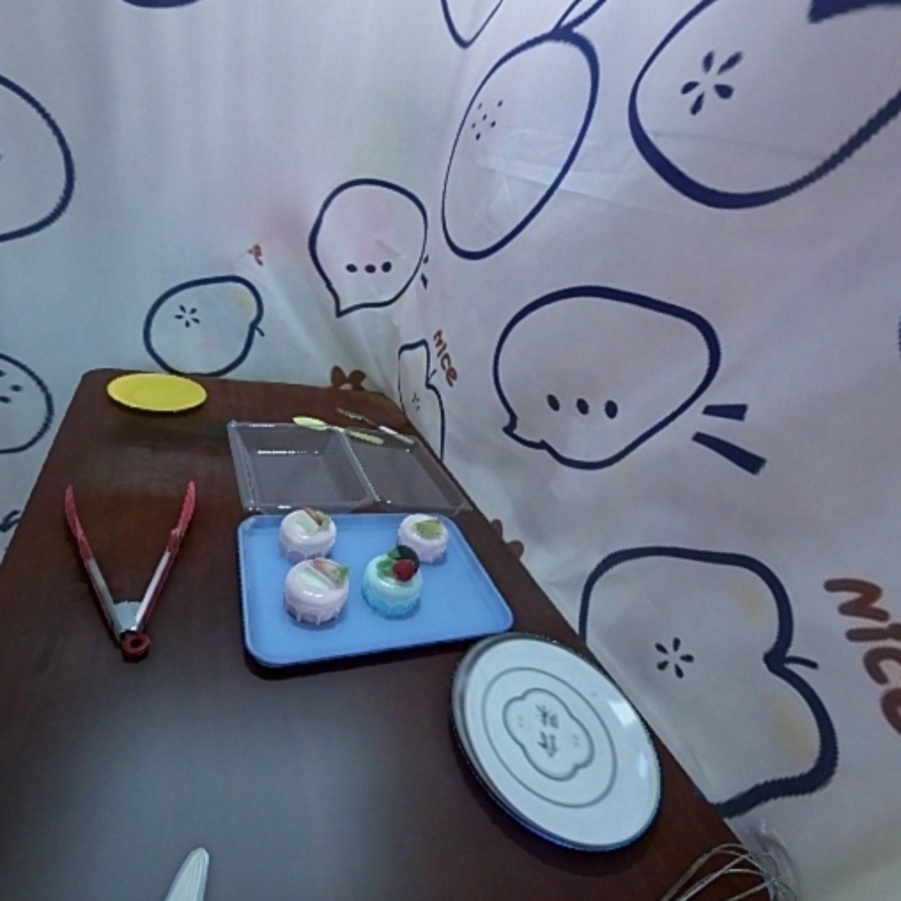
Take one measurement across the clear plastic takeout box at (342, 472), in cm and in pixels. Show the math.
Real size ≈ 34.1 cm
Opposite edges: (235, 466), (449, 478)
Size in the image = √((449 − 235)² + (478 − 466)²) = 214 px
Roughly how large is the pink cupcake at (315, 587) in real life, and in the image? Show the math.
Real size ≈ 6.9 cm
Opposite edges: (313, 624), (318, 557)
Size in the image = √((318 − 313)² + (624 − 557)²) = 67 px
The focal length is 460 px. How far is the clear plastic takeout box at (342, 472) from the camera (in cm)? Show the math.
Distance from the camera = focal length × real size ÷ size in the image = 460 × 34.1 ÷ 214 = 73.3 cm
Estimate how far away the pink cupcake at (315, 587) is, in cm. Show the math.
Distance from the camera = focal length × real size ÷ size in the image = 460 × 6.9 ÷ 67 = 47.4 cm
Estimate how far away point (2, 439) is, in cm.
87.6
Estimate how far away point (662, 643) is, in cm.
49.9
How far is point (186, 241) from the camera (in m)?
0.774
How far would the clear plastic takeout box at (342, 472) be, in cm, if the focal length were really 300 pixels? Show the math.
Distance from the camera = focal length × real size ÷ size in the image = 300 × 34.1 ÷ 214 = 47.8 cm
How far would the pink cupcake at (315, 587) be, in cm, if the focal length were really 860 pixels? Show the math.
Distance from the camera = focal length × real size ÷ size in the image = 860 × 6.9 ÷ 67 = 88.6 cm
